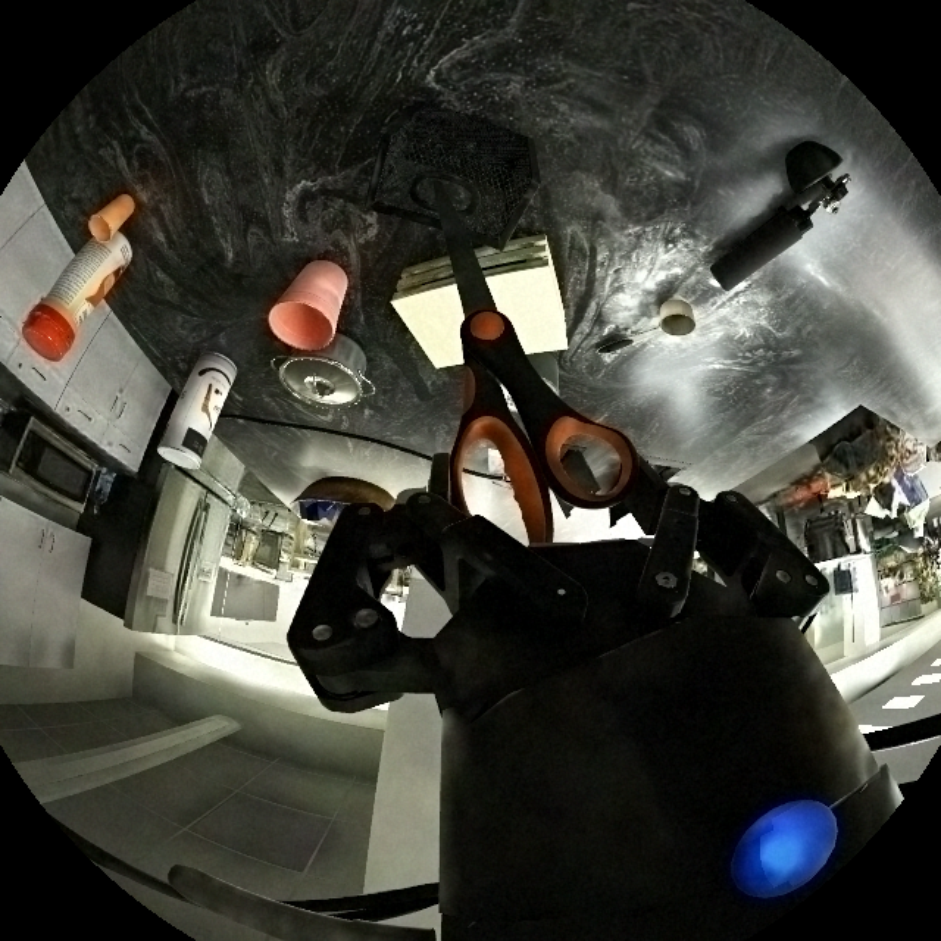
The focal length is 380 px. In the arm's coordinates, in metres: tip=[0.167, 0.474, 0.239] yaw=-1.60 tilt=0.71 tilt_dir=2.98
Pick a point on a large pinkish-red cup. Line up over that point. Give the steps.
Large pinkish-red cup: at (315, 330)
Spot straight below the gripper: (529, 202)
Gap right in the picture ≈ -0.225 m
Gap up in the picture ≈ -0.129 m
Picture right, in the arm's axes = (cos(yaw), sin(yaw)) = (cos(-1.60), sin(-1.60)) = (-0.029, -1.000)
Picture up, in the arm's axes = (-sin(yaw), cos(yaw)) = (1.000, -0.029)
Move = gap right · picture right + gap up · picture up = -0.225 · (-0.029, -1.000) + (-0.129) · (1.000, -0.029) = (-0.122, 0.229) m
New position = tip + move = (0.167, 0.474) + (-0.122, 0.229) = (0.045, 0.703) m
Length of the move = √((-0.122)² + 0.229²) = 0.259 m
Lined up before moving (within 0.02 m)? 0.259 ≥ 0.02, so no
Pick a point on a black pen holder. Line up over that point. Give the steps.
Black pen holder: at (384, 159)
Spot straight below the gripper: (529, 202)
Gap right in the picture ≈ -0.094 m
Gap up in the picture ≈ 0.080 m
Picture right, in the arm's axes = (cos(yaw), sin(yaw)) = (cos(-1.60), sin(-1.60)) = (-0.029, -1.000)
Picture up, in the arm's axes = (-sin(yaw), cos(yaw)) = (1.000, -0.029)
Move = gap right · picture right + gap up · picture up = -0.094 · (-0.029, -1.000) + 0.080 · (1.000, -0.029) = (0.083, 0.092) m
New position = tip + move = (0.167, 0.474) + (0.083, 0.092) = (0.250, 0.566) m
Length of the move = √(0.083² + 0.092²) = 0.124 m
Lined up before moving (within 0.02 m)? 0.124 ≥ 0.02, so no
